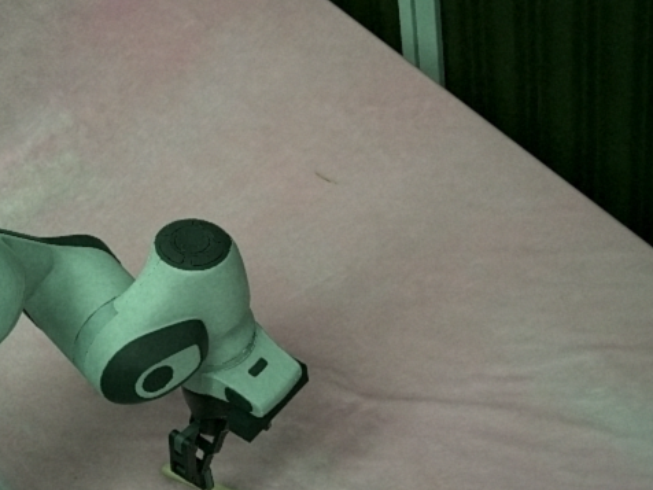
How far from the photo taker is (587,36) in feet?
9.227

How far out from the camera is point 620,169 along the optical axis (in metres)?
2.960

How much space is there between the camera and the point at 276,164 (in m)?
2.720

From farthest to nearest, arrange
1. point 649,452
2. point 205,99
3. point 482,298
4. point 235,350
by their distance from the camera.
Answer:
point 205,99, point 482,298, point 649,452, point 235,350

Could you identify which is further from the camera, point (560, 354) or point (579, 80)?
point (579, 80)

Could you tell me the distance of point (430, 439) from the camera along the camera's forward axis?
2.437m

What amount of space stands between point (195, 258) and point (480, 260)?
25.97 inches

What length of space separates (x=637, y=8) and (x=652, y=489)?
648 mm

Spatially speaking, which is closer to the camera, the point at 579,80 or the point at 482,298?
the point at 482,298

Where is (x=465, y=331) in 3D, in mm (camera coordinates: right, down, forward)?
(157, 97, 2529)

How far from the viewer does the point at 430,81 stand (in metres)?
2.787

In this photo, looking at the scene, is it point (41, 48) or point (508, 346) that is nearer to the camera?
point (508, 346)

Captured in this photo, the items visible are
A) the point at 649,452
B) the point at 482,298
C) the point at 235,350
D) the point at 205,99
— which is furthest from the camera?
the point at 205,99

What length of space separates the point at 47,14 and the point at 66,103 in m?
0.169

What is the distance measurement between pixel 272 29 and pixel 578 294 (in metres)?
0.583

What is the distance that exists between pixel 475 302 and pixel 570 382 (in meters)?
0.155

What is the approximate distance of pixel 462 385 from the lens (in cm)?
248.1

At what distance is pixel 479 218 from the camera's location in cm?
263.5

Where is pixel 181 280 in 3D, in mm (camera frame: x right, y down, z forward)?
(-129, 32, 2001)

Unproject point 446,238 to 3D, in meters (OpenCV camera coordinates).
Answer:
(0.140, -0.008, 2.621)

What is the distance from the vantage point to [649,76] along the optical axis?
2.797 m

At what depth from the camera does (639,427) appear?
95.44 inches

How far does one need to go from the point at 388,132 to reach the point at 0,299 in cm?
99.3
